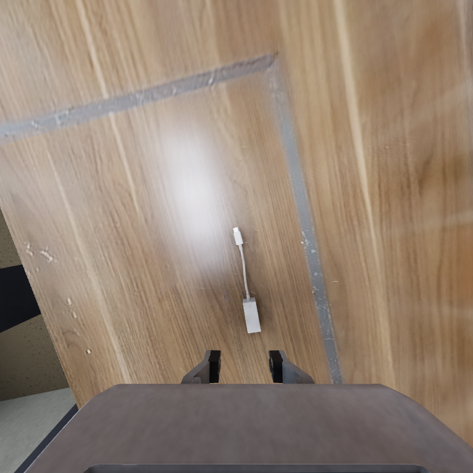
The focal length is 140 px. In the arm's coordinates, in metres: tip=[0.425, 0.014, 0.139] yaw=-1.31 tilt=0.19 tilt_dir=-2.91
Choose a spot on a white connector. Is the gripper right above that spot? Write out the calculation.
White connector: at (253, 310)
Where the gripper would land: (241, 305)
Error right in the image ≈ 0.017 m
Error up in the image ≈ 0.002 m
Image right, in the arm's axes = (cos(yaw), sin(yaw)) = (cos(-1.31), sin(-1.31)) = (0.258, -0.966)
Image up, in the arm's axes = (-sin(yaw), cos(yaw)) = (0.966, 0.258)
Move = error right × image right + error up × image up = 0.017 × (0.258, -0.966) + 0.002 × (0.966, 0.258) = (0.006, -0.016) m
Target = tip + move = (0.425, 0.014) + (0.006, -0.016) = (0.431, -0.002) m
Distance to move = √(0.006² + (-0.016)²) = 0.017 m
Lined up (within 0.02 m)? 0.017 < 0.02, so yes
